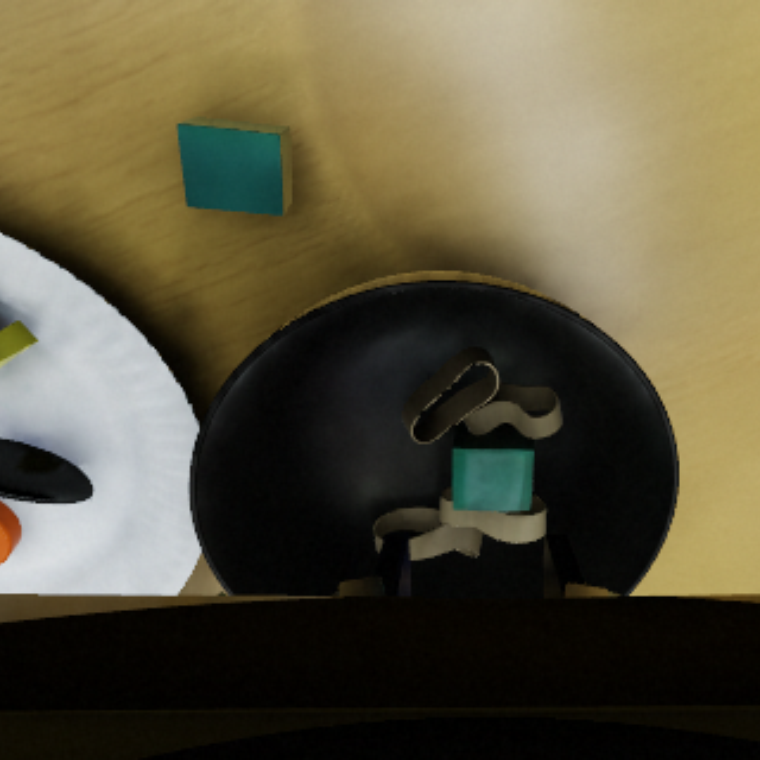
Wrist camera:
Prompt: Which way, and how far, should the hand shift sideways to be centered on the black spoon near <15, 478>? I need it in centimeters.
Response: left 18.5 centimeters

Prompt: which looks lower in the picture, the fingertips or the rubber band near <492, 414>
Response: the fingertips

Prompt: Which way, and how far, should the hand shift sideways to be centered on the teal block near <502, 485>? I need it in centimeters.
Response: right 1.2 centimeters

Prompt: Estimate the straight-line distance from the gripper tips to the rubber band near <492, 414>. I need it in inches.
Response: 3.1 inches

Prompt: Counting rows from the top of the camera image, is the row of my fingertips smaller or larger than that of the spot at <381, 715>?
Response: smaller

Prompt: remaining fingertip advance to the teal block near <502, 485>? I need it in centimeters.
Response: 6.9 centimeters

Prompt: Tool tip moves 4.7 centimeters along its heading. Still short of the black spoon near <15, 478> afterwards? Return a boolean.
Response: true

